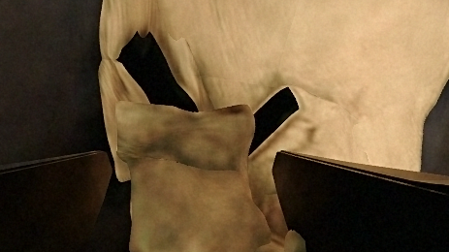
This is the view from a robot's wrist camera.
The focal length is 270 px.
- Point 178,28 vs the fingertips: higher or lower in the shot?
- higher
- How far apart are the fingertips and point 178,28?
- 6.8 centimeters
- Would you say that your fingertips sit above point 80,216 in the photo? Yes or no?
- yes
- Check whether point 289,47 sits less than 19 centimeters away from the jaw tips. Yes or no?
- yes
